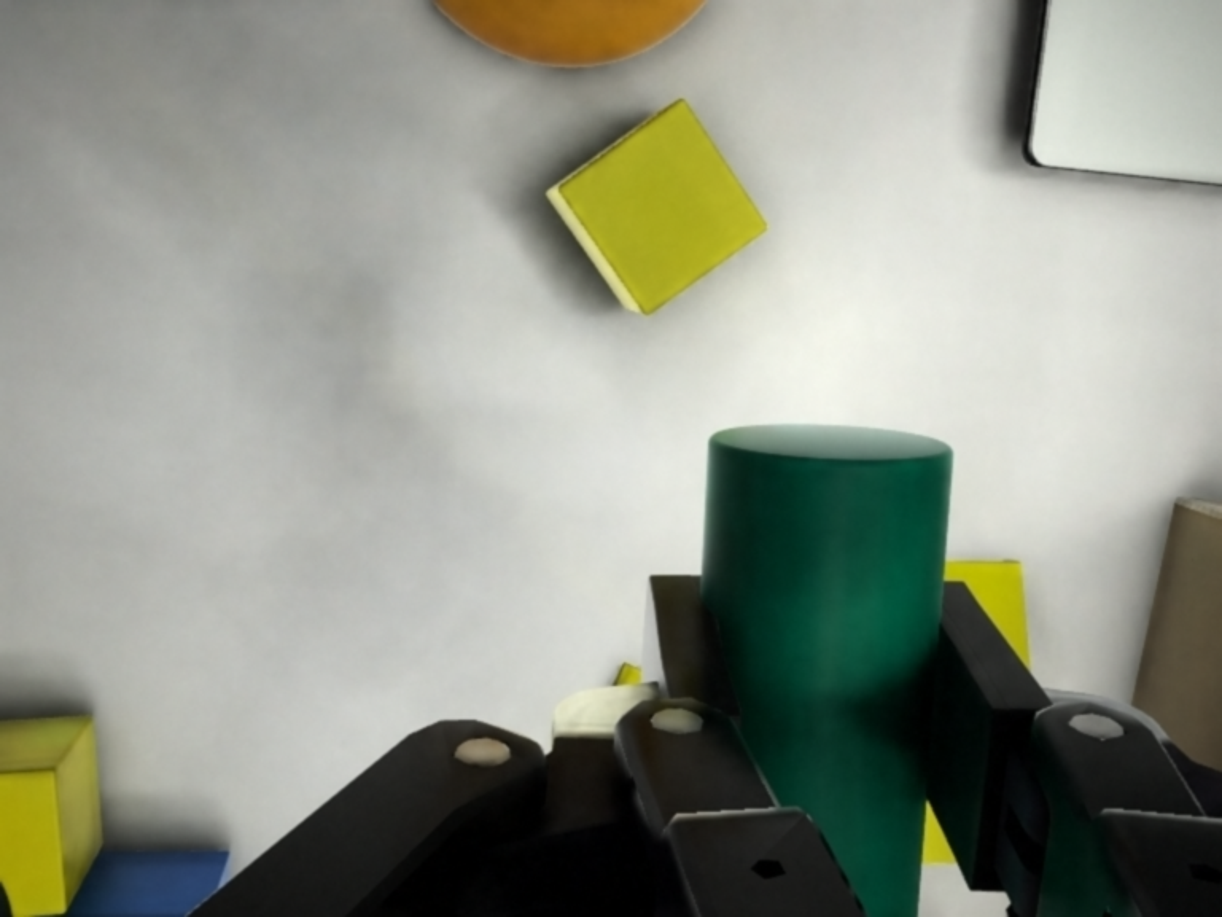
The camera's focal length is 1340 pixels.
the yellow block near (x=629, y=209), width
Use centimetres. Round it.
Approximately 3 centimetres.
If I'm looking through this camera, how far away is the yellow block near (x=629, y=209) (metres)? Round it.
Approximately 0.25 metres.
